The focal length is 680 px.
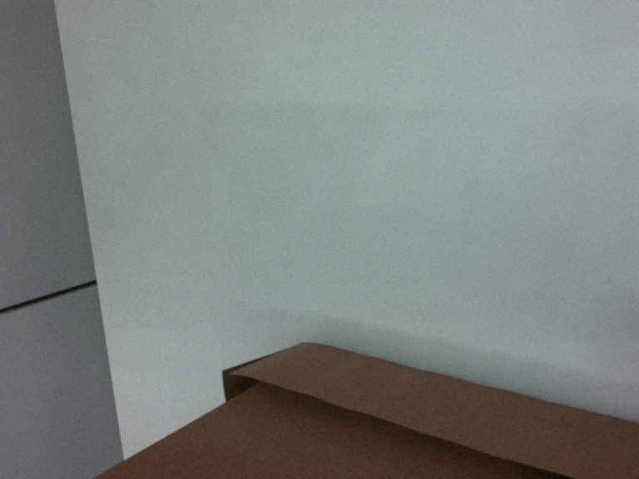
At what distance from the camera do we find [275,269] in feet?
1.205

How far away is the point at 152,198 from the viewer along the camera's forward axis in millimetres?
417

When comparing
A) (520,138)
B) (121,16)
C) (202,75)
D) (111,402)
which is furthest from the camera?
(111,402)

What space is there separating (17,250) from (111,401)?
161 mm

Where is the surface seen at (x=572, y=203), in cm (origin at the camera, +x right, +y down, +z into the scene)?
(9.9, -1.4, 26.4)

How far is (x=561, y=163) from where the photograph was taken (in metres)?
0.263

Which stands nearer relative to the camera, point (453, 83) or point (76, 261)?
point (453, 83)

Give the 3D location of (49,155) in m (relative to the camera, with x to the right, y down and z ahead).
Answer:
(-0.201, -0.062, 0.503)

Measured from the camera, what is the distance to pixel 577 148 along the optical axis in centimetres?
25.8

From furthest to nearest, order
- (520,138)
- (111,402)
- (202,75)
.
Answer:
(111,402) > (202,75) > (520,138)

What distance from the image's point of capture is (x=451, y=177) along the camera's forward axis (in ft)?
0.960

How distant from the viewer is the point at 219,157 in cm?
37.5

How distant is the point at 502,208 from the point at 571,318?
2.07 inches

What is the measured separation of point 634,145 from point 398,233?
0.108 m

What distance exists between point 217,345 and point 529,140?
228mm

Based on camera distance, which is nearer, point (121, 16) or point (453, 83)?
point (453, 83)

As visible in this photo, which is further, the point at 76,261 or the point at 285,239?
the point at 76,261

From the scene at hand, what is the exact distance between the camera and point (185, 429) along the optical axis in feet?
0.935

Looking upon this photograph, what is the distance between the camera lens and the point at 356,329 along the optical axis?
1.124ft

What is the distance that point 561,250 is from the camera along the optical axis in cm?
27.1

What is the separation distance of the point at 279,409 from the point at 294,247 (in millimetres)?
92

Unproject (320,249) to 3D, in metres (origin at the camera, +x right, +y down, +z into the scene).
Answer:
(0.001, 0.005, 0.345)

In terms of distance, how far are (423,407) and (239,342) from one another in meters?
0.154
